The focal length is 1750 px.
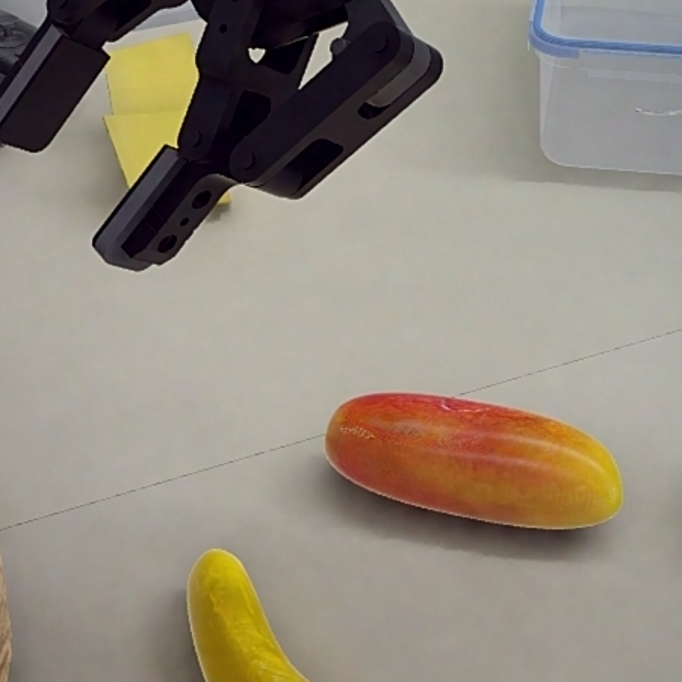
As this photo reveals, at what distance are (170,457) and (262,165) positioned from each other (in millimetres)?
282

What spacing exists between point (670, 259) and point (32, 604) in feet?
1.16

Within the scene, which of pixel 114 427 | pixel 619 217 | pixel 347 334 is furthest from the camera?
pixel 619 217

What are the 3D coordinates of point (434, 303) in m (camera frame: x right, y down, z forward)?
(0.043, -0.017, 0.808)

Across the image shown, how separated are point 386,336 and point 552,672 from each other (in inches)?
8.24

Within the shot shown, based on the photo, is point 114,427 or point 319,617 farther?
point 114,427

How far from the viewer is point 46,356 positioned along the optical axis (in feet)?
2.55

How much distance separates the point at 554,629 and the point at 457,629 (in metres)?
0.04

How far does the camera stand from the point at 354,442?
26.62 inches

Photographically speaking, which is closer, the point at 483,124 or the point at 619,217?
the point at 619,217

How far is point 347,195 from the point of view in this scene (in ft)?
2.90

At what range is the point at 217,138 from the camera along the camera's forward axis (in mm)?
471

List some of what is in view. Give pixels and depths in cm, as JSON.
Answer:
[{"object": "red yellow mango", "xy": [413, 440], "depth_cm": 66.7}, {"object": "yellow banana", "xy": [248, 661], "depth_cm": 58.5}]

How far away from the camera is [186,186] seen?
479 mm

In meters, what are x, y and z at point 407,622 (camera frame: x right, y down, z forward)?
(0.025, 0.104, 0.645)

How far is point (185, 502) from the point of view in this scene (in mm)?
699

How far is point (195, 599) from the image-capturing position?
0.62m

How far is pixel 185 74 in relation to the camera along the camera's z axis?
3.005ft
